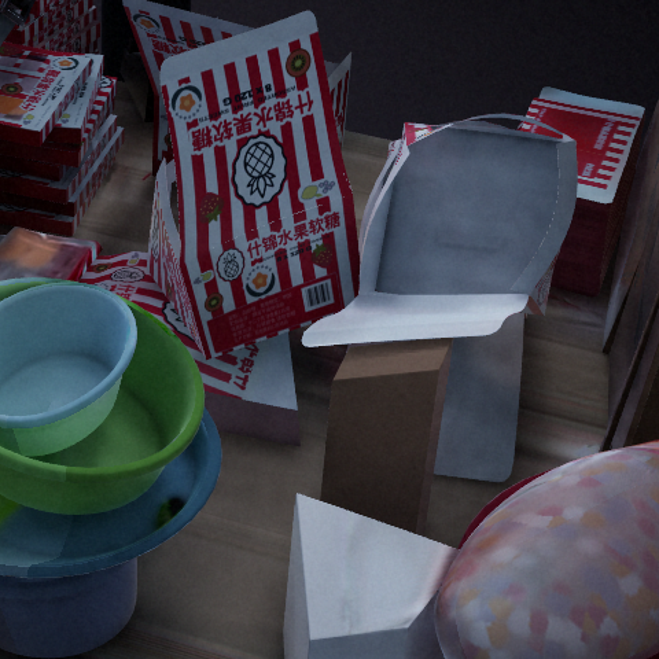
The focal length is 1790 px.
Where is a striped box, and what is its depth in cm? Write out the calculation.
Location: (290, 207)
Edge pixels: (210, 44), (272, 337)
Size in pixels = sqrt((272 - 210)^2 + (337 - 44)^2) = 299 px
Real size: about 35.5 cm
Depth = focal length * real size / size in pixels = 1790 * 35.5 / 299 = 212.5 cm
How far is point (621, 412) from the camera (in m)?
2.045
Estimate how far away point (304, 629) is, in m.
1.596
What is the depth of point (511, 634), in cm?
148.2
